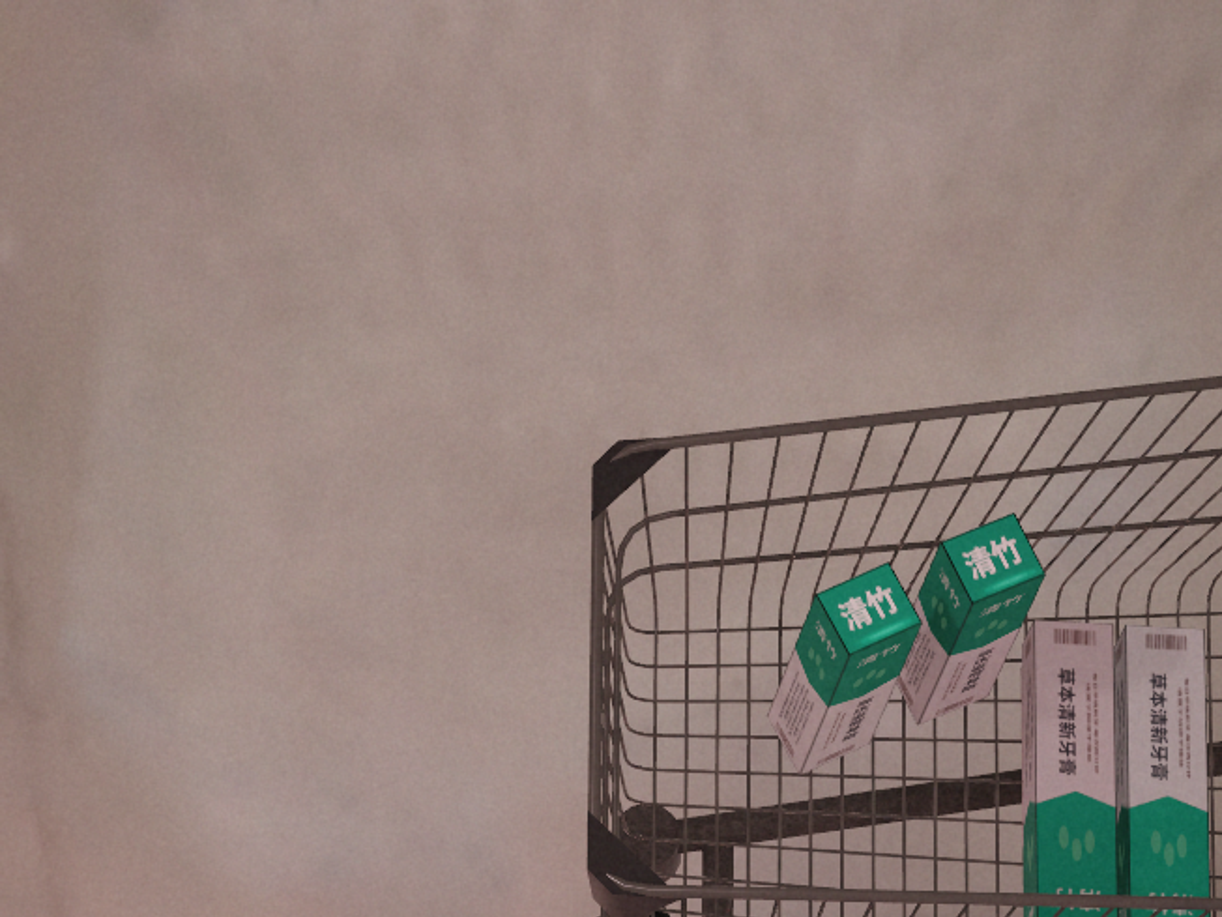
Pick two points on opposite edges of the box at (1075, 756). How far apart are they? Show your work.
Real span ≈ 6.2 cm
Edge pixels: (1023, 757), (1115, 756)
Span in pixels = √((1115 - 1023)² + (757 - 756)²) = 92 px
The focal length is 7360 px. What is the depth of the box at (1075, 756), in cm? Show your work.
Distance = focal length × real span / span in pixels = 7360 × 6.2 / 92 = 496.0 cm
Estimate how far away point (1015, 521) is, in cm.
468.0
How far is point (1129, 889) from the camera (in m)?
4.742
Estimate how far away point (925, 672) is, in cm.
479.6
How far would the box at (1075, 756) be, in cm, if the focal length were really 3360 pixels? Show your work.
Distance = focal length × real span / span in pixels = 3360 × 6.2 / 92 = 226.4 cm
